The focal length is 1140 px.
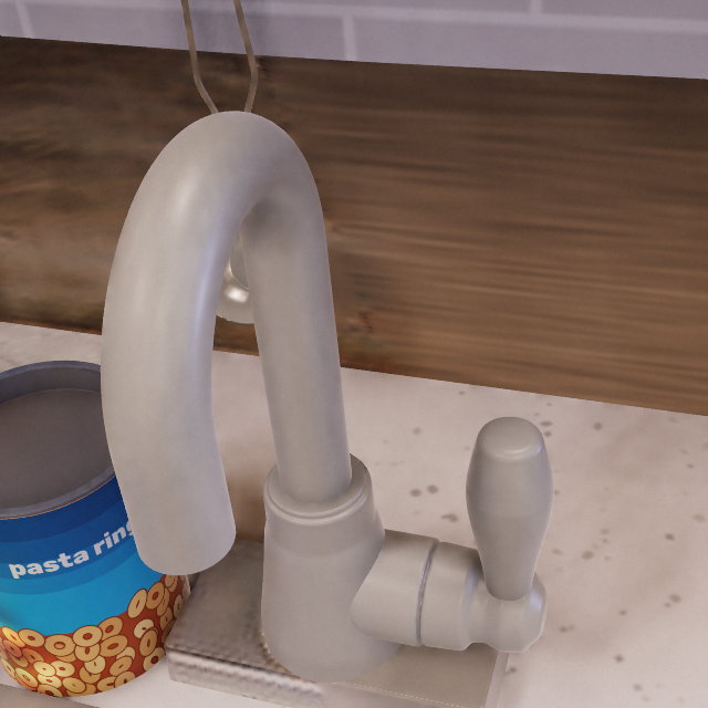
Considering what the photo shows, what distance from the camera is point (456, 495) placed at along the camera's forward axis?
1.309 ft

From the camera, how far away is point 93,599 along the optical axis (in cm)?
32.1

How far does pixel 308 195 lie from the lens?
241mm

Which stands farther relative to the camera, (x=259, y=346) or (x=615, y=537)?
(x=615, y=537)

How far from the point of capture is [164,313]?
18.9cm

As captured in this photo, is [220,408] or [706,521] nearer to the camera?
[706,521]

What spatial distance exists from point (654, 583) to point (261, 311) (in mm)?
175

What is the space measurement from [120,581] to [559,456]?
0.17 metres

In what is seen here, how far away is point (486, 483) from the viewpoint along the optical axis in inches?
10.77

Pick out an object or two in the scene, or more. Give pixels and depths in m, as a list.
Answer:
- tap spout (294,324): 0.260 m
- tap lever (506,476): 0.270 m

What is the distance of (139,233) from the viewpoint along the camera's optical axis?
0.631 ft

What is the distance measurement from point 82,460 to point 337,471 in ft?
0.26

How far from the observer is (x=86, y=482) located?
0.32 m

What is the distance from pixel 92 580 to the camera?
1.041ft

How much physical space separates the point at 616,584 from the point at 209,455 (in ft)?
0.66

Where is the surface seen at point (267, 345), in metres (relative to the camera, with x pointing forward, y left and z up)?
(0.267, 0.020, 0.002)

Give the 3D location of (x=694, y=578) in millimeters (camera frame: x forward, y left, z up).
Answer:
(362, -108, -71)

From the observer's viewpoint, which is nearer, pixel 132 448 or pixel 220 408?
pixel 132 448
